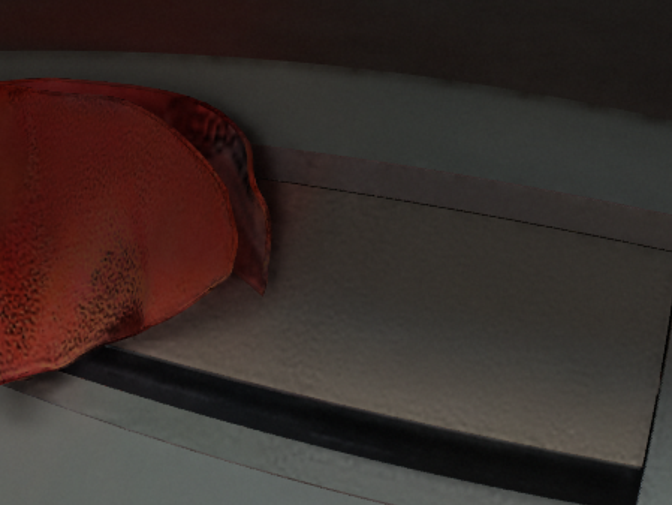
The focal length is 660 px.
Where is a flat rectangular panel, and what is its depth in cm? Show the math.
Pixel: (527, 360)
Edges: (372, 414), (415, 203)
Apparent size = √((415 − 372)² + (414 − 203)²) = 215 px
Actual size ≈ 7.7 cm
Depth = focal length × actual size ÷ apparent size = 660 × 7.7 ÷ 215 = 23.6 cm
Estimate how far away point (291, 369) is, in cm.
23.5
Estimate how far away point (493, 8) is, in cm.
17.0
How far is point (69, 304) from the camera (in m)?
0.25
